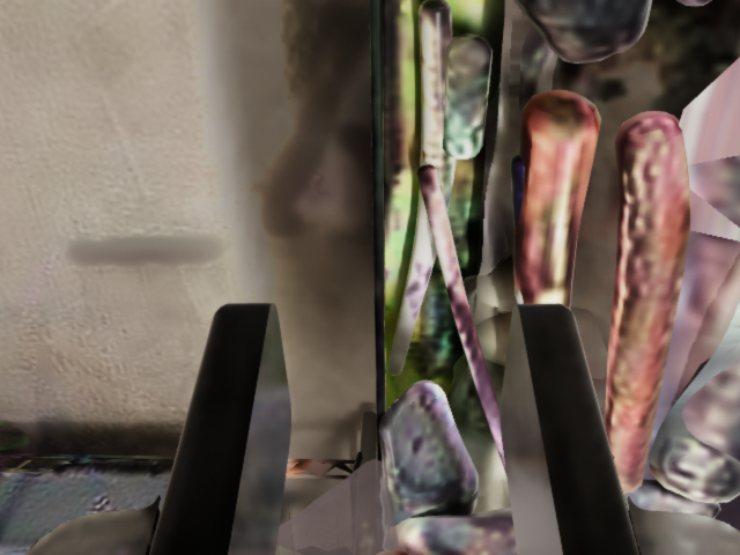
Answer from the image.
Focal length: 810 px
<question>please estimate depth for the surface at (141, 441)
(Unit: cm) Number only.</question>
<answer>138.0</answer>
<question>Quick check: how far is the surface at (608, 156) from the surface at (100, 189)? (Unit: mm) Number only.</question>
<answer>958</answer>
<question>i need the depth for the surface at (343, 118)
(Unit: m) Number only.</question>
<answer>1.001</answer>
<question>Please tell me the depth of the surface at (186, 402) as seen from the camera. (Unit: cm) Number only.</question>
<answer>132.0</answer>
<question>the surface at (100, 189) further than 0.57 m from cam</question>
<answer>Yes.</answer>
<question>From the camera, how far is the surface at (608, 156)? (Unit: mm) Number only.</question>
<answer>218</answer>
